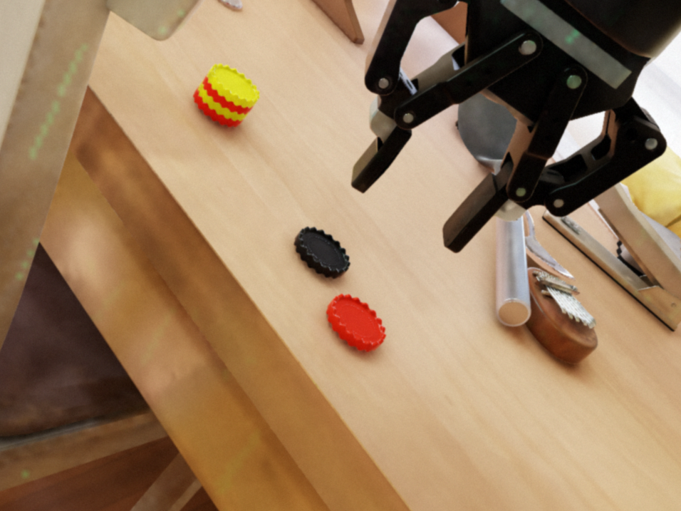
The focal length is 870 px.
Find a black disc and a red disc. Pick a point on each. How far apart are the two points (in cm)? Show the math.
Black disc: at (308, 246), depth ≈ 45.1 cm
Red disc: at (343, 318), depth ≈ 42.3 cm
Gap in the image plane ≈ 3.8 cm
Depth gap = 45.1 - 42.3 = 2.8 cm
Straight-line distance = sqrt(gap in the image plane^2 + depth gap^2) = sqrt(3.8^2 + 2.8^2) = 4.7 cm
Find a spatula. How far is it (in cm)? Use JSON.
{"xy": [516, 284], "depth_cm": 53.6}
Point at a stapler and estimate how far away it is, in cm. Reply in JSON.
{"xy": [664, 297], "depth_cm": 70.7}
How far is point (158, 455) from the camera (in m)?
1.282
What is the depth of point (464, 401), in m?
0.444
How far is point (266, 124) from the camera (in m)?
0.539
